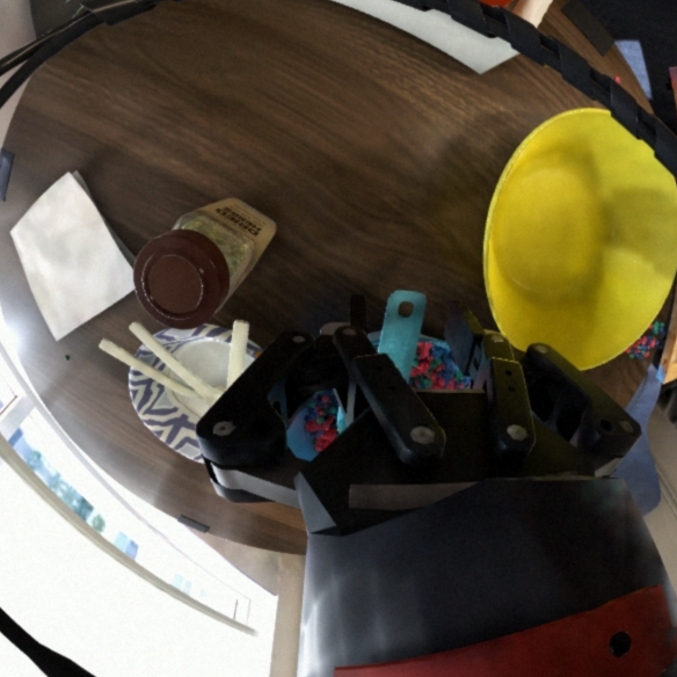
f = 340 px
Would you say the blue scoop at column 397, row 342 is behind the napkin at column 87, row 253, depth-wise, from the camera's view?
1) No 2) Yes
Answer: 1)
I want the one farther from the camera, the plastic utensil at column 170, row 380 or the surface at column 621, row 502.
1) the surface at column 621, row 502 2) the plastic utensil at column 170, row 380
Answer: 2)
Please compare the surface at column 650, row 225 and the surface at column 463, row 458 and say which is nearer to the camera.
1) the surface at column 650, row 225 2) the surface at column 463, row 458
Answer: 2)
